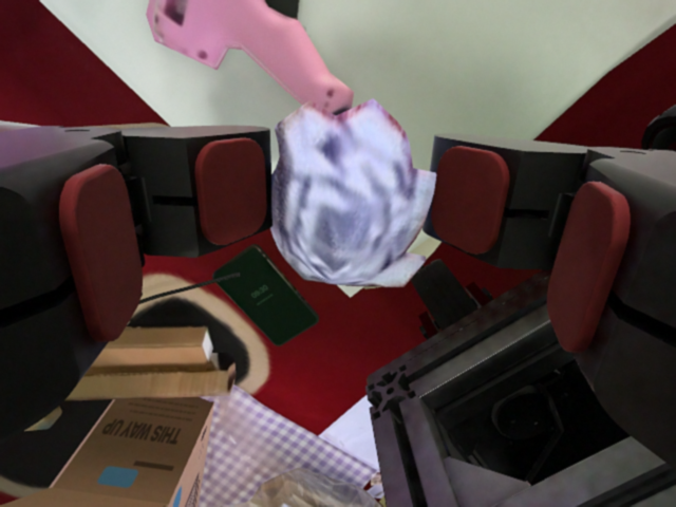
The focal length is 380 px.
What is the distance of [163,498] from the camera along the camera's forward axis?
1.382 ft

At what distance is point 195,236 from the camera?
121mm

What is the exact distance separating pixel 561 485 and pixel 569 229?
0.146 meters

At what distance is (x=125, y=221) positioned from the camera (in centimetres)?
8.5

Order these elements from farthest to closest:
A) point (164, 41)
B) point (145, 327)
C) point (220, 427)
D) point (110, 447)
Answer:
point (220, 427) > point (145, 327) > point (110, 447) > point (164, 41)

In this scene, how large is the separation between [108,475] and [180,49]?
1.512ft

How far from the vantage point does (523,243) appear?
4.76 inches

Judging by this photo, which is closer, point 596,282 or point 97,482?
point 596,282

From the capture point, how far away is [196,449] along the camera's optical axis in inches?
20.26

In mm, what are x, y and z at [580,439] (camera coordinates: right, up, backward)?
(220, -169, -341)

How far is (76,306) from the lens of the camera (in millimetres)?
68

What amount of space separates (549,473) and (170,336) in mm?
465

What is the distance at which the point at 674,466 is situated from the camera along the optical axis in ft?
0.197

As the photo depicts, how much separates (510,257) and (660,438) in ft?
0.223

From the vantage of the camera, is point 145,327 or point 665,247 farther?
point 145,327

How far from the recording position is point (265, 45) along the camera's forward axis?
221 millimetres

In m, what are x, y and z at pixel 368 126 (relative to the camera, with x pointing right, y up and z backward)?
(0.011, 0.046, -0.136)
